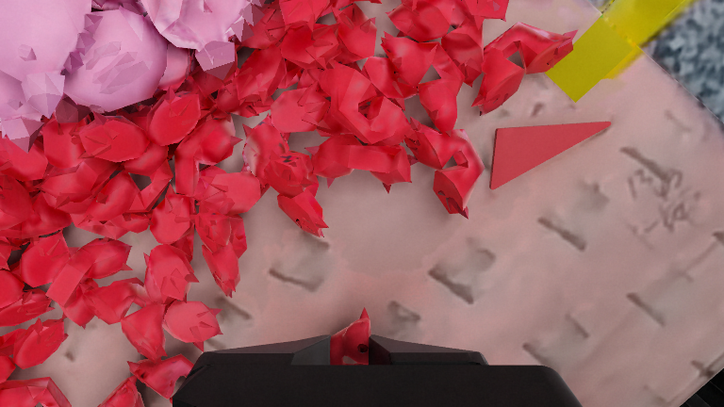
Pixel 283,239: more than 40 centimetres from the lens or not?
No.
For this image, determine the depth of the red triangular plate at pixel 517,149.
Roughly 17.3 centimetres.
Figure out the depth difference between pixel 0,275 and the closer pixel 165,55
2.4 centimetres farther.
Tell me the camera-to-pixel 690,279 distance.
18.4 centimetres, roughly.
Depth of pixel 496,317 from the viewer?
Approximately 18.6 centimetres.
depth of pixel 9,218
It's about 15.5 centimetres away.
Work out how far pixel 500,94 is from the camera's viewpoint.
Depth: 16.4 centimetres.
